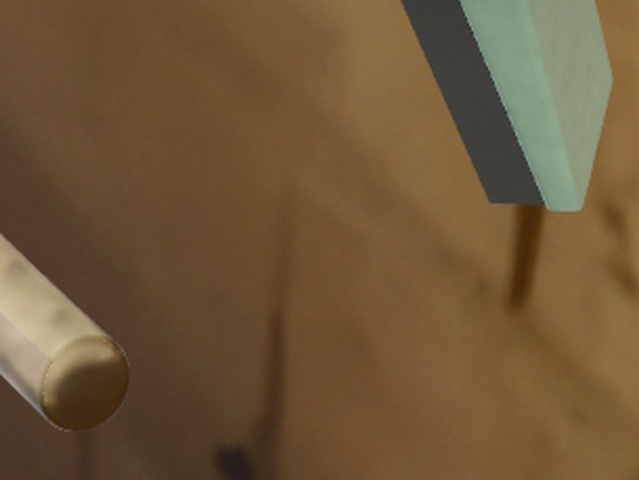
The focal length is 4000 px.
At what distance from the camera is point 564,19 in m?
0.498

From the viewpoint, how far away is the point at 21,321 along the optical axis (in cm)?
75.8

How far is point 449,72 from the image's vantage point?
19.53 inches

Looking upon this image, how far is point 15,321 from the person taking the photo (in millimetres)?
759

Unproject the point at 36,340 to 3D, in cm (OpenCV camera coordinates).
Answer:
(-5.3, 1.9, 75.1)

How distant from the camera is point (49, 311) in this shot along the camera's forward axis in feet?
2.485

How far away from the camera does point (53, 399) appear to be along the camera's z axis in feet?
2.451

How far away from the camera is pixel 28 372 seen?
0.750 meters

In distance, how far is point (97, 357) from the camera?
74.9cm

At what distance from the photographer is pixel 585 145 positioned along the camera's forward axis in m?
0.514
